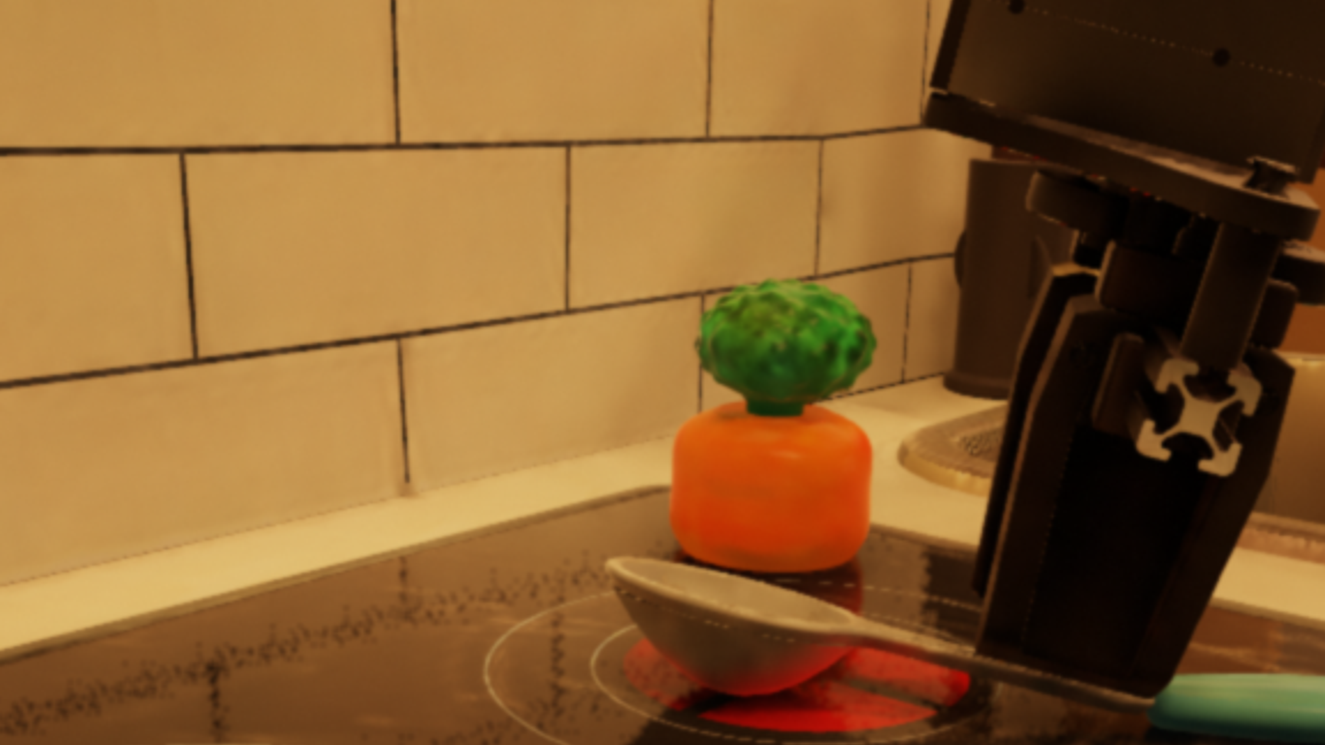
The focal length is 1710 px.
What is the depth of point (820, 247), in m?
0.46
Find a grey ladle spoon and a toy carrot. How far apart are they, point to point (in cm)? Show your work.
Grey ladle spoon: at (714, 631), depth ~ 22.1 cm
Toy carrot: at (780, 513), depth ~ 29.4 cm
Difference across the image ~ 2.3 cm
Depth difference = 29.4 - 22.1 = 7.3 cm
Distance = sqrt(difference across the image**2 + depth difference**2) = sqrt(2.3**2 + 7.3**2) = 7.7 cm
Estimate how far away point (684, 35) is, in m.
0.40
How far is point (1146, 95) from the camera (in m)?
0.20
